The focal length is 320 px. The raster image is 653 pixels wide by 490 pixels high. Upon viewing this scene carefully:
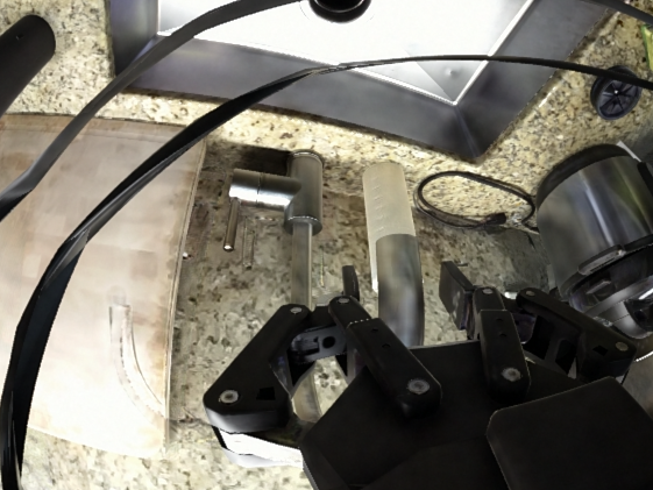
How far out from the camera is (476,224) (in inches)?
21.20

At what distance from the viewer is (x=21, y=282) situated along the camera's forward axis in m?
0.241

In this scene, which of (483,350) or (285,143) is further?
(285,143)

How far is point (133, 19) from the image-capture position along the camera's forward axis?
0.284 m

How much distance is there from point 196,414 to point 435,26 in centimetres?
59.5

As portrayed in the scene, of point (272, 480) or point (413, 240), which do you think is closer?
point (413, 240)

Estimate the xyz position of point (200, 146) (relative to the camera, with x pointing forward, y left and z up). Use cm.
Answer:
(35.8, 15.3, 11.8)

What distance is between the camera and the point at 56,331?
0.243 metres

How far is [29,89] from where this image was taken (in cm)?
26.3

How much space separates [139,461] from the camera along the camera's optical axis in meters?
0.247

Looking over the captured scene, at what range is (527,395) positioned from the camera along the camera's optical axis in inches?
2.63

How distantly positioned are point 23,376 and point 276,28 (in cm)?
49.3

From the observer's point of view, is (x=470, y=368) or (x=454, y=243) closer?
(x=470, y=368)

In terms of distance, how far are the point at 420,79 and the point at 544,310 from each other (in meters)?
0.479

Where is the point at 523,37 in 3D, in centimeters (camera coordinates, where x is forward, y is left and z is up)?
(33.8, -28.1, 30.2)

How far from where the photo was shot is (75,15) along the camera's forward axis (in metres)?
0.204

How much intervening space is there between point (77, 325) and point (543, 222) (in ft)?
2.137
